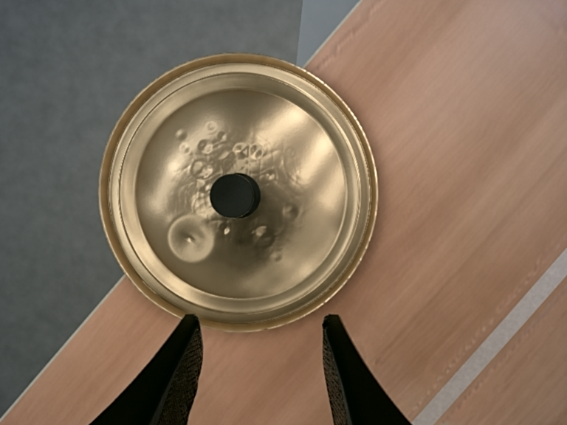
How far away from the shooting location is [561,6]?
0.194m

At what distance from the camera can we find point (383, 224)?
0.201 m

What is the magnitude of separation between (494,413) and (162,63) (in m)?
1.027

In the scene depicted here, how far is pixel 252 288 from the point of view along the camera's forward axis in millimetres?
200

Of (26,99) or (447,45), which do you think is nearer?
(447,45)

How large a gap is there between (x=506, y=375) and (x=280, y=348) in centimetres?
15.0

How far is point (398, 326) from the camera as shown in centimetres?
20.5

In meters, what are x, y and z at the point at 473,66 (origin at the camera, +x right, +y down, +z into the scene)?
(0.118, -0.091, 0.196)

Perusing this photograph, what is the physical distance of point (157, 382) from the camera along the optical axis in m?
0.094

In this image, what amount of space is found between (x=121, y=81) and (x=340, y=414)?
3.440 ft

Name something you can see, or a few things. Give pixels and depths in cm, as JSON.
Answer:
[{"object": "gold lid", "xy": [209, 189], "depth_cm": 18.9}]

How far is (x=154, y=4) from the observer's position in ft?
2.956

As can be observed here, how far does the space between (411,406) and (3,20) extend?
1319 mm

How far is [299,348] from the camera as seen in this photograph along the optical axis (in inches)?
8.09

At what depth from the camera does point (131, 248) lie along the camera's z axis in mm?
196

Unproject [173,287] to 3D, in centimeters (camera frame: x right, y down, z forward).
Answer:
(-6.9, 4.7, 19.9)

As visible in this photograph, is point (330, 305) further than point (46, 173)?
No

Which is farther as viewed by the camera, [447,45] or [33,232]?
[33,232]
